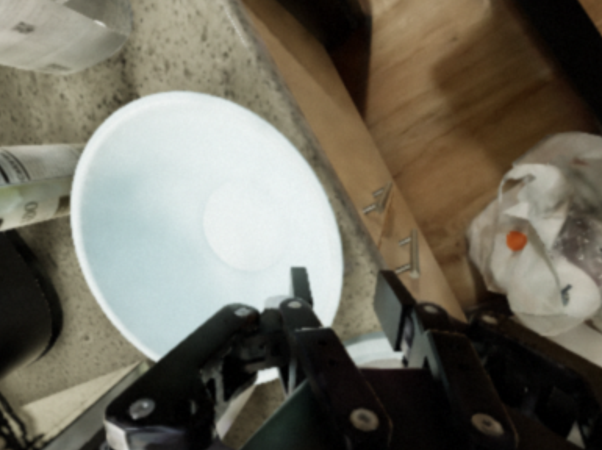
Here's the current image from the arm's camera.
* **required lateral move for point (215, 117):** Left.
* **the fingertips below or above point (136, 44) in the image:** Below.
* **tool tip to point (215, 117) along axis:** 5.9 cm.
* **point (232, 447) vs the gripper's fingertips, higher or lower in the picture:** Lower.
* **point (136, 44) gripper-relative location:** Left 13.6 cm; up 12.8 cm; forward 15.0 cm.
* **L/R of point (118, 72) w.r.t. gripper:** Left.
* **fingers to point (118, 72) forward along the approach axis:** 15.7 cm.
